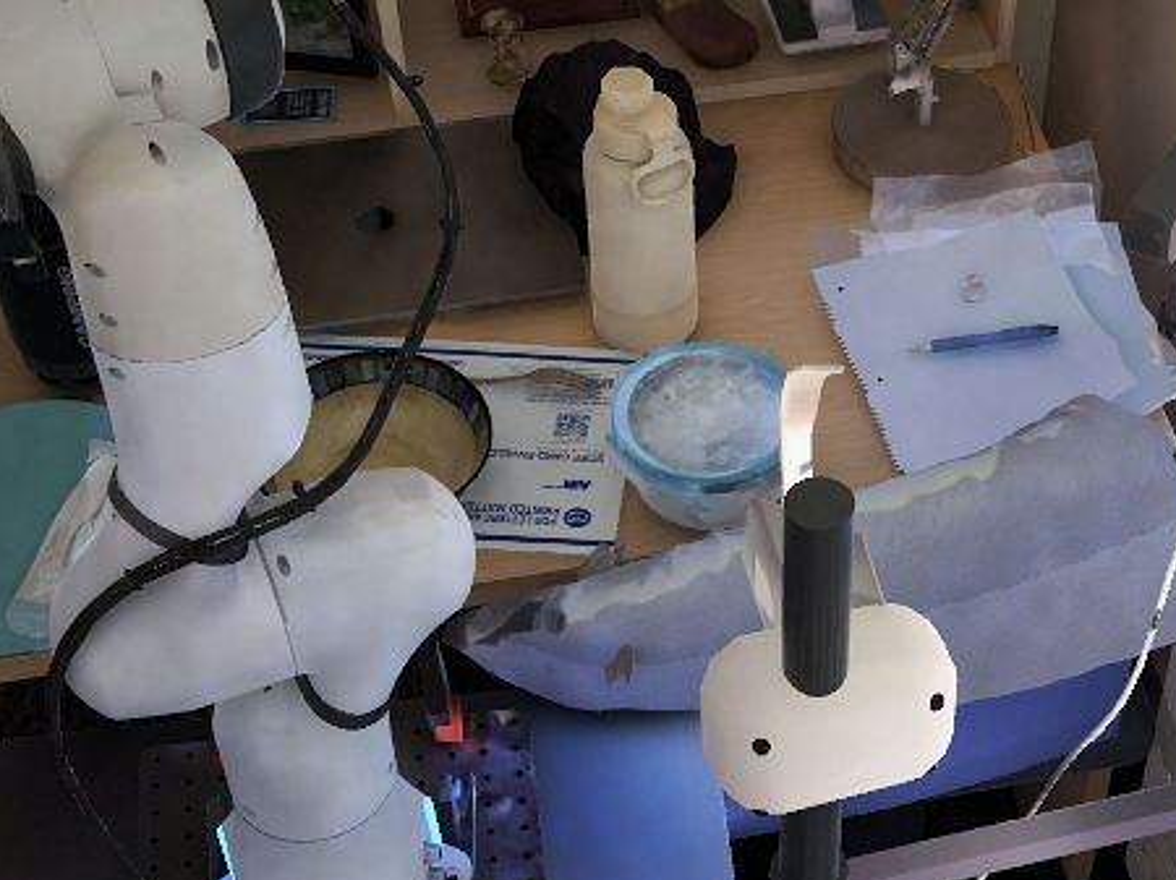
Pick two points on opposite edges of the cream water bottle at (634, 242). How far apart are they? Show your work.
Real size ≈ 8.8 cm
Edges: (591, 245), (694, 239)
Size in the image = √((694 − 591)² + (245 − 239)²) = 103 px
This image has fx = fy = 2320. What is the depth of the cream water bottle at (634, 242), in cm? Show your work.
Distance from the camera = focal length × real size ÷ size in the image = 2320 × 8.8 ÷ 103 = 198.2 cm
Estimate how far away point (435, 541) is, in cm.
139.3
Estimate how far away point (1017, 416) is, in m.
1.967
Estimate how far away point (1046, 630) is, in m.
1.854
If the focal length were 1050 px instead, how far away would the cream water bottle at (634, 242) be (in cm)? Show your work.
Distance from the camera = focal length × real size ÷ size in the image = 1050 × 8.8 ÷ 103 = 89.7 cm
